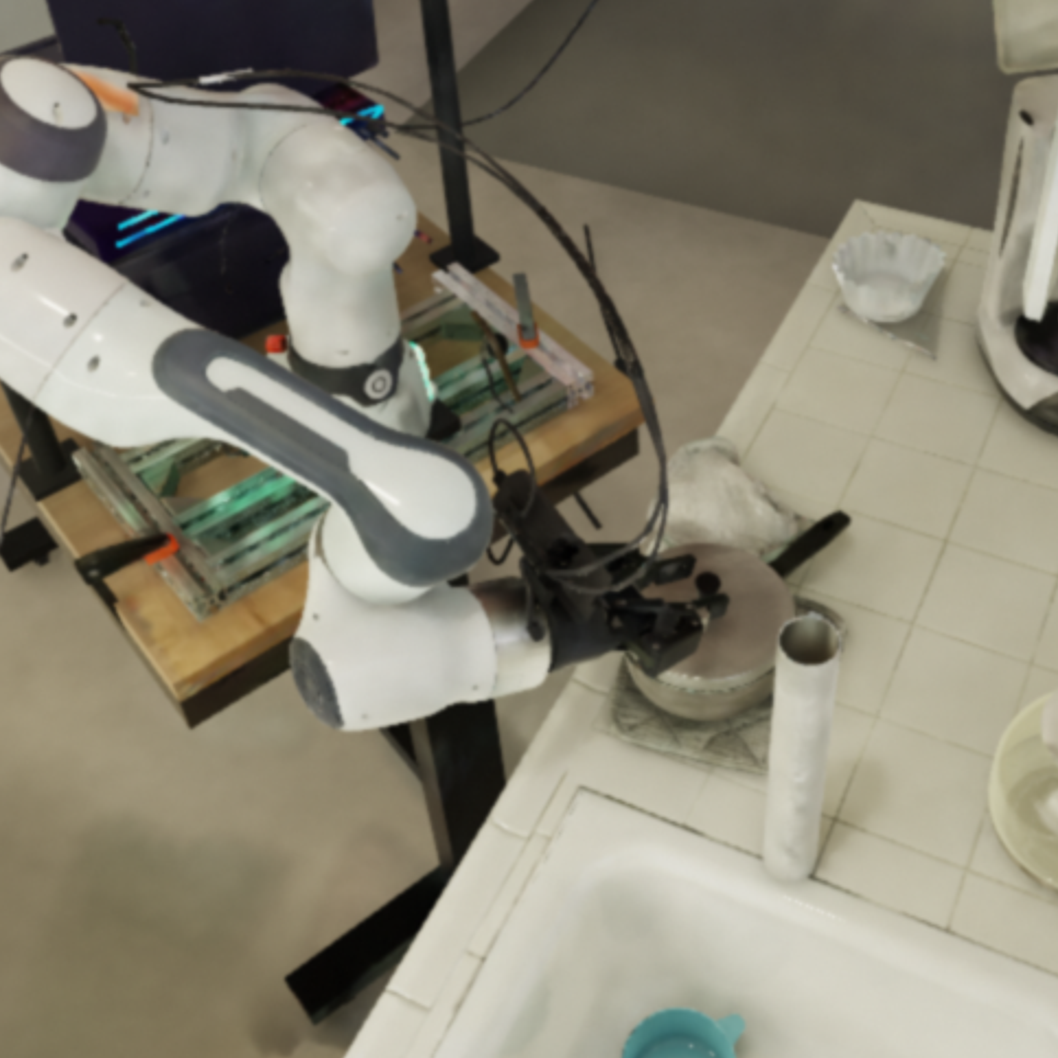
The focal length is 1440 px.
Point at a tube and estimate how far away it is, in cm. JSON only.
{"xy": [800, 780], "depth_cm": 105.4}
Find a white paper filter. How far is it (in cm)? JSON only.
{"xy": [877, 274], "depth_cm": 172.7}
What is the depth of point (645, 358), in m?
3.013
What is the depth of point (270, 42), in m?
1.623
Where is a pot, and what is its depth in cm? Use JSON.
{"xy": [660, 695], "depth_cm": 124.5}
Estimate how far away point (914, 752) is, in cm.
123.9
